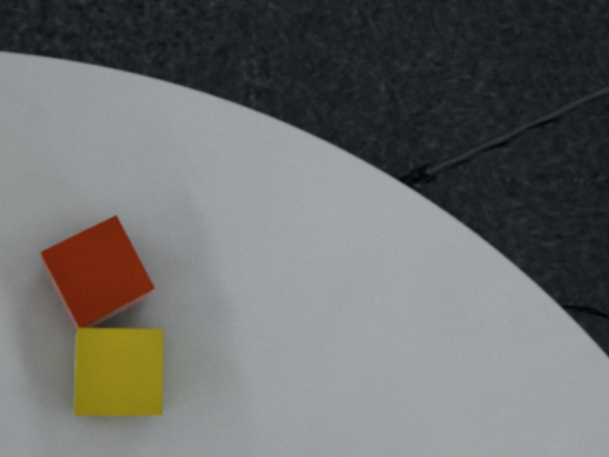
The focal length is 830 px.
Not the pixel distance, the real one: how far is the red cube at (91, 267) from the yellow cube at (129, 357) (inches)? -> 2.2
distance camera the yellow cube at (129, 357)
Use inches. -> 18.4
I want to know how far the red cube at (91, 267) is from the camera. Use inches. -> 18.6
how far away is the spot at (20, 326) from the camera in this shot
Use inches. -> 19.7
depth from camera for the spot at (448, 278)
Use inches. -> 23.2
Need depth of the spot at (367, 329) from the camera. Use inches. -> 22.2
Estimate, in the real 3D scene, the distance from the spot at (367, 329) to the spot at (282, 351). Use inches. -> 2.4
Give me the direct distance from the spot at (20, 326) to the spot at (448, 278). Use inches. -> 11.4
